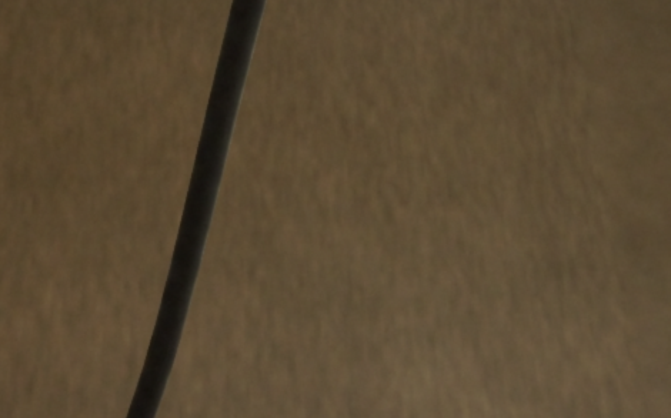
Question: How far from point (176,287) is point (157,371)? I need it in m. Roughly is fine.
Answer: The distance is about 0.02 metres.

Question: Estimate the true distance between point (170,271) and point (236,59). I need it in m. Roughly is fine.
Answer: Around 0.05 metres, point to point.

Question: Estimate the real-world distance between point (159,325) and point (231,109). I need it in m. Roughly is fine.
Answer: 0.05 metres or so.

